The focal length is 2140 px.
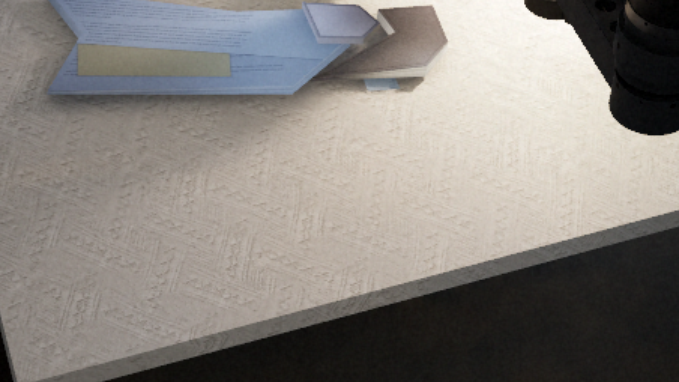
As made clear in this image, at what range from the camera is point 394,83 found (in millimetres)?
2500

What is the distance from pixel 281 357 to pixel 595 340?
47.8cm

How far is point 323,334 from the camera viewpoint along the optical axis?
10.520 feet

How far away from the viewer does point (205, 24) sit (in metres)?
2.52

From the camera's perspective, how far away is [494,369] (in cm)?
318.8

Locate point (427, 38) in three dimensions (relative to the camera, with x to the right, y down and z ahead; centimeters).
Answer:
(10.4, -18.0, 253.3)

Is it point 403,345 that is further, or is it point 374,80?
point 403,345

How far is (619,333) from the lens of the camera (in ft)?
10.68

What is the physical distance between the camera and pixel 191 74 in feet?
8.08

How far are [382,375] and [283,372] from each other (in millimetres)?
146

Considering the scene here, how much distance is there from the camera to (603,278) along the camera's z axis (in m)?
3.33

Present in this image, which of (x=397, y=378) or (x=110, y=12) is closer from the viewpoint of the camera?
(x=110, y=12)

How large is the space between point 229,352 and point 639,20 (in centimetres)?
124.3

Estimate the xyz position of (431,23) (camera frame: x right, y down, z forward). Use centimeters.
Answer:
(11.0, -20.0, 255.4)

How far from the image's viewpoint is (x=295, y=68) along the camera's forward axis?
8.149 ft

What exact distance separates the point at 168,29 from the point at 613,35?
1.848ft
